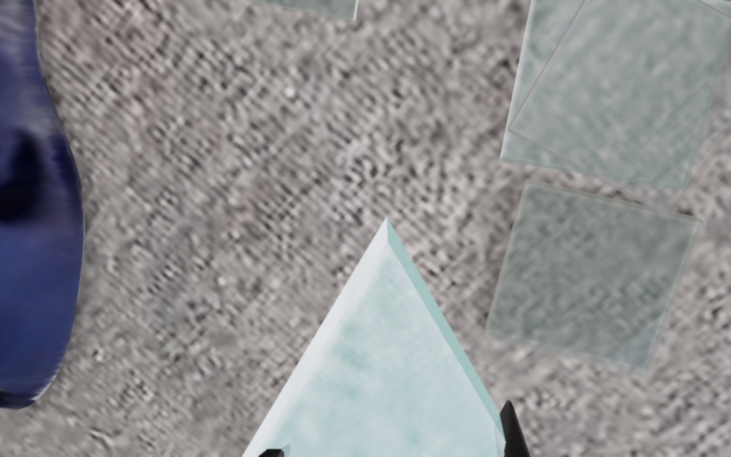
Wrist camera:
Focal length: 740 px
- whether the glass square at (x=591, y=260) is farther from the viewer than the point at (x=218, y=365)
- no
- Judging from the image, how far is the glass square at (x=591, y=260) from the point at (x=420, y=10)? No need to be exact.
- Straight-line distance, the glass square at (x=591, y=260) to the point at (x=420, y=10): 3 in.
- From this vantage point, how far off is the point at (x=339, y=239)? No need to be exact.
- The point at (x=339, y=239) is at a depth of 9 in.
- What's the camera's distance to the point at (x=193, y=183)? No need to be exact.
- The distance between the lens and the point at (x=193, y=183) is 9 in.
- How much distance separates the camera from the point at (x=420, y=10)? No need to be exact.
- From the lens, the point at (x=420, y=10) is about 8 in away.
- The point at (x=141, y=54) is how far from the camera? No need to be exact.
- Measured from the camera, the point at (x=141, y=54) is 9 in away.
